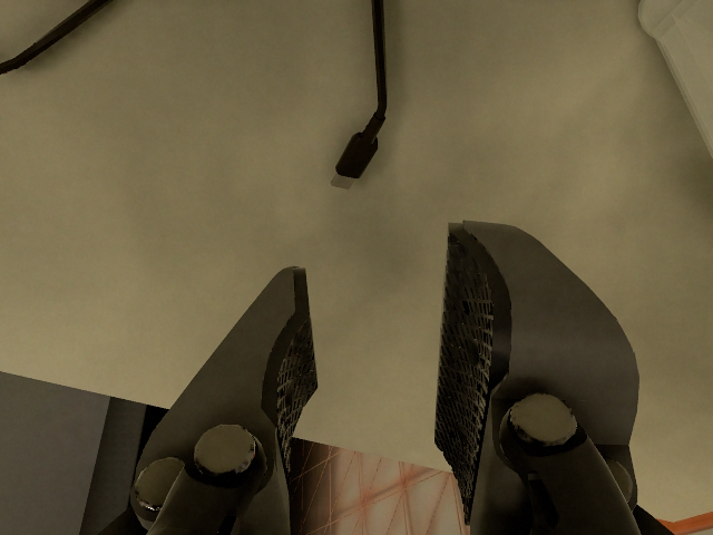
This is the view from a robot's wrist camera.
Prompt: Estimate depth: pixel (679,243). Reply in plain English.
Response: It's 25.4 cm away.

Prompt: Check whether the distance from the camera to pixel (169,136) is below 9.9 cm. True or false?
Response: False.

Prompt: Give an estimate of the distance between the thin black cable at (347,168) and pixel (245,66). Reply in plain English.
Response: About 4.6 cm apart.

